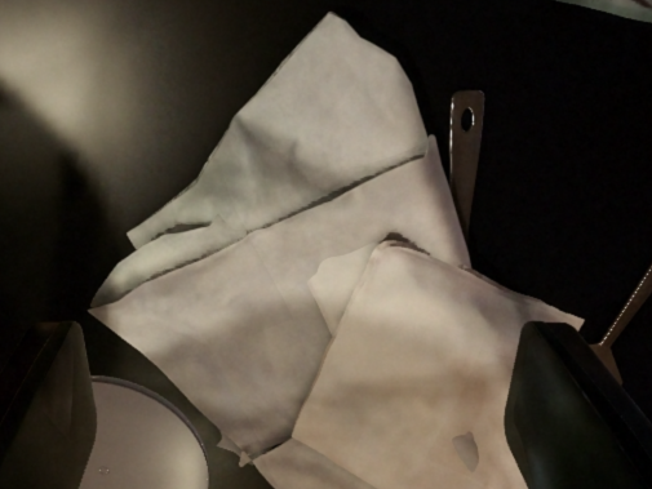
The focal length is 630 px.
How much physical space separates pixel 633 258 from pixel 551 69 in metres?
0.139

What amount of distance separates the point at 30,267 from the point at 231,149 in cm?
16.3

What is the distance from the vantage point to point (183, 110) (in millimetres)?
364

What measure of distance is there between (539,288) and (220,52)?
0.833ft

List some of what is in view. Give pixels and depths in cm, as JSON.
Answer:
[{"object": "white towels", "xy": [345, 159], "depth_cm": 36.8}]

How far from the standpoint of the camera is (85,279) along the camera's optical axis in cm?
40.7

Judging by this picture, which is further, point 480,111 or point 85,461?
point 480,111

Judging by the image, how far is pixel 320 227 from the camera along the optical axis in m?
0.375

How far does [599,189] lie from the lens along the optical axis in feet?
1.307

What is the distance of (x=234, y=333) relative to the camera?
41.5cm

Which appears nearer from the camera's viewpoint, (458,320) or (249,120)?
(249,120)

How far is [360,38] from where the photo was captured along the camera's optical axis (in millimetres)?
336

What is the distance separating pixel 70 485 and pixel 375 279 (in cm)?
31.1

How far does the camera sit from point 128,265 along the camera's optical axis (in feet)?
1.262

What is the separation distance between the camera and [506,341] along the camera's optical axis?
1.315 feet

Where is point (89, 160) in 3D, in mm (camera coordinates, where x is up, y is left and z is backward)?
(51, 145, -373)

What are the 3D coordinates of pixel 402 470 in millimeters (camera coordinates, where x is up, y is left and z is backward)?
(-148, -49, -417)

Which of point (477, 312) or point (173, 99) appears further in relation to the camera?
point (477, 312)
